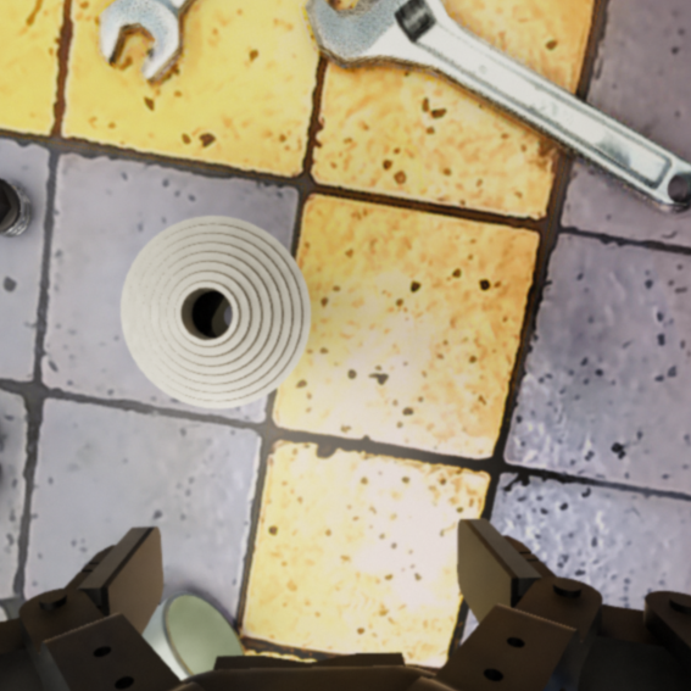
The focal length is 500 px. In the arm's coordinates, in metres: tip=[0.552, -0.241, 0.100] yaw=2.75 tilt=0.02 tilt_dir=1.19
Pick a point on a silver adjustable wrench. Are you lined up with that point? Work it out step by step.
Silver adjustable wrench: pixel (395, 20)
Going straight down, the gripper lands at: (307, 424)
Error right in the picture ≈ 0.056 m
Error up in the picture ≈ 0.234 m
Picture right, in the arm's axes = (cos(yaw), sin(yaw)) = (cos(2.75), sin(2.75)) = (-0.924, 0.382)
Picture up, in the arm's axes = (-sin(yaw), cos(yaw)) = (-0.382, -0.924)
Move = error right × picture right + error up × picture up = 0.056 × (-0.924, 0.382) + 0.234 × (-0.382, -0.924) = (-0.141, -0.195) m
Goal = tip + move = (0.552, -0.241) + (-0.141, -0.195) = (0.411, -0.436) m
Length of the move = √((-0.141)² + (-0.195)²) = 0.241 m
Lined up (within 0.02 m)? 0.241 ≥ 0.02, so no
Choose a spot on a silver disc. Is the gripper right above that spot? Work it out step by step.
Silver disc: pixel (160, 319)
Going straight down, the gripper lands at: (307, 424)
Error right in the picture ≈ -0.053 m
Error up in the picture ≈ 0.069 m
Picture right, in the arm's axes = (cos(yaw), sin(yaw)) = (cos(2.75), sin(2.75)) = (-0.924, 0.382)
Picture up, in the arm's axes = (-sin(yaw), cos(yaw)) = (-0.382, -0.924)
Move = error right × picture right + error up × picture up = -0.053 × (-0.924, 0.382) + 0.069 × (-0.382, -0.924) = (0.023, -0.084) m
Goal = tip + move = (0.552, -0.241) + (0.023, -0.084) = (0.575, -0.325) m
Length of the move = √(0.023² + (-0.084)²) = 0.087 m
Lined up (within 0.02 m)? 0.087 ≥ 0.02, so no
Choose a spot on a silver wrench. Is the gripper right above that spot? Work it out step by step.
Silver wrench: pixel (163, 7)
Going straight down, the gripper lands at: (307, 424)
Error right in the picture ≈ -0.076 m
Error up in the picture ≈ 0.248 m
Picture right, in the arm's axes = (cos(yaw), sin(yaw)) = (cos(2.75), sin(2.75)) = (-0.924, 0.382)
Picture up, in the arm's axes = (-sin(yaw), cos(yaw)) = (-0.382, -0.924)
Move = error right × picture right + error up × picture up = -0.076 × (-0.924, 0.382) + 0.248 × (-0.382, -0.924) = (-0.025, -0.258) m
Goal = tip + move = (0.552, -0.241) + (-0.025, -0.258) = (0.527, -0.499) m
Length of the move = √((-0.025)² + (-0.258)²) = 0.259 m
Lined up (within 0.02 m)? 0.259 ≥ 0.02, so no
